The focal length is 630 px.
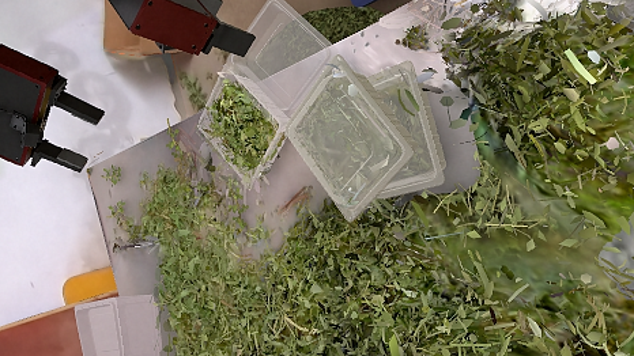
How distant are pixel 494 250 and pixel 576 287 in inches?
3.19

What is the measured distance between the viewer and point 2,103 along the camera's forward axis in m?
0.834

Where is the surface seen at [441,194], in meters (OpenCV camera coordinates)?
(0.136, 0.019, 0.699)

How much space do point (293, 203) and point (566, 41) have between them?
39.8 centimetres

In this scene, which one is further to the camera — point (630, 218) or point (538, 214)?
point (538, 214)

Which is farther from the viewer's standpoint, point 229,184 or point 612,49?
point 229,184

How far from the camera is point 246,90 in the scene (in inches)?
32.93

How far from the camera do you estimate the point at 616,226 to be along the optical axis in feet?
1.927

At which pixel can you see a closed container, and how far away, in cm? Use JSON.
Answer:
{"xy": [354, 122], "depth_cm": 60.5}

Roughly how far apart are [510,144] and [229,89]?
0.395 metres

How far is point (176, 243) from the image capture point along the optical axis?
39.94 inches

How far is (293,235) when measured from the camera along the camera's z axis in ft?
2.795

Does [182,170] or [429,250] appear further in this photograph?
[182,170]

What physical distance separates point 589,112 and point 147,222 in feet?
2.396

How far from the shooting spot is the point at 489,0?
0.622m

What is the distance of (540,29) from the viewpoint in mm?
602

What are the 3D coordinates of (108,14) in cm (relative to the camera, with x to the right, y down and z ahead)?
(-66.8, -52.4, 200.4)

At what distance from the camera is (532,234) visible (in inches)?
24.63
